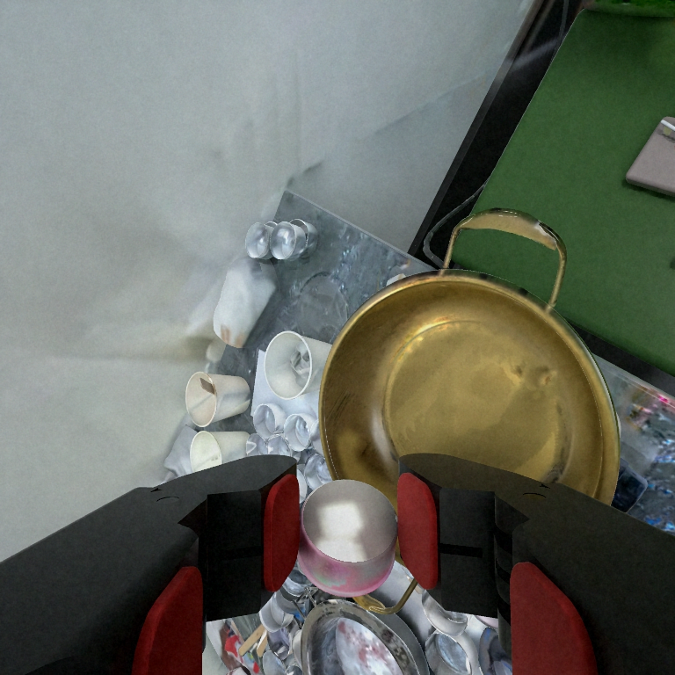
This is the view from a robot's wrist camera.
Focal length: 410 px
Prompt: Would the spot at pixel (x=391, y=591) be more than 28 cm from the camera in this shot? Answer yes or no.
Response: yes

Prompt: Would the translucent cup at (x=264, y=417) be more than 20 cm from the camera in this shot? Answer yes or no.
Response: yes

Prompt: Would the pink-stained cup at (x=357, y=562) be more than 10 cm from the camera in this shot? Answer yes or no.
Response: yes

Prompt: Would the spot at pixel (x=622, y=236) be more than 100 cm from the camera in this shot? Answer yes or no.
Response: no

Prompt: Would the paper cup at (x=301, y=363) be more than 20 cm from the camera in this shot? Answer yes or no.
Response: yes

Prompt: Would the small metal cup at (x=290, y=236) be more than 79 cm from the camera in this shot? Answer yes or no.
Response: no

